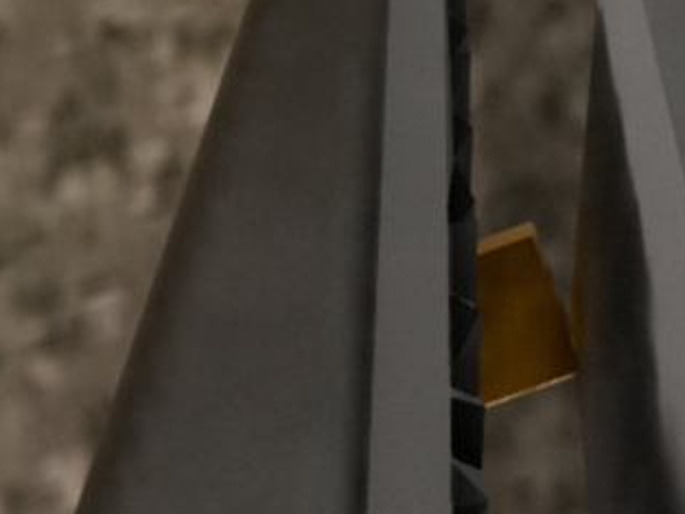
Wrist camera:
Range to point <594, 399>? Give it in cm. approximately 8.3 cm
What is the true 3D distance from point <274, 270> to point <386, 31>? Give it in cm. approximately 1.9 cm
How distant is point <281, 27> from point <594, 399>? Give it in cm. approximately 2.6 cm
Compared with point <611, 270>, is point <274, 270> farther from the camera? Return a boolean. false
Say the depth of point <618, 504>. Give it in cm. approximately 7.4 cm
Range to point <386, 31>? Give it in cm. approximately 6.9 cm
What's the camera's distance to point <281, 27>? Give it in cm. approximately 6.6 cm
